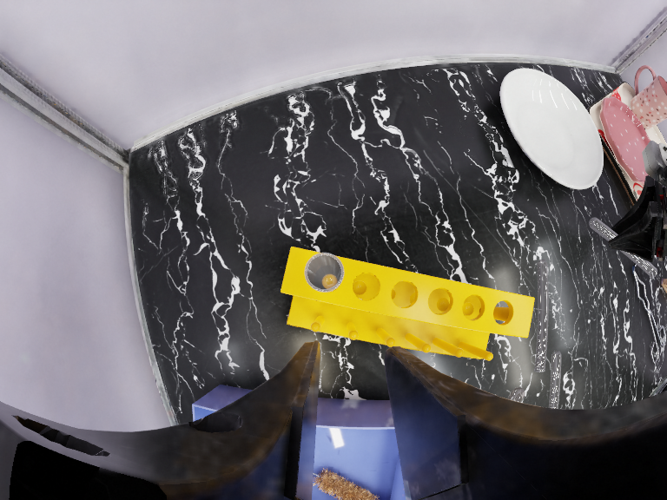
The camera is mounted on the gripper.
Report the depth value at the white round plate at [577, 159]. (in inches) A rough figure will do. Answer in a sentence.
The range from the camera to the white round plate at [577, 159] is 13 inches.
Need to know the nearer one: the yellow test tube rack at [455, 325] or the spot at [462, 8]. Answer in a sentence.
Between the yellow test tube rack at [455, 325] and the spot at [462, 8], the one more in the foreground is the yellow test tube rack at [455, 325].
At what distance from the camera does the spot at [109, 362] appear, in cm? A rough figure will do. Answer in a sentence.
From the viewpoint of this photo, the spot at [109, 362] is 28 centimeters away.
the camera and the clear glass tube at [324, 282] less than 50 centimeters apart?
Yes
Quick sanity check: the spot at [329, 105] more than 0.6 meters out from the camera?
No
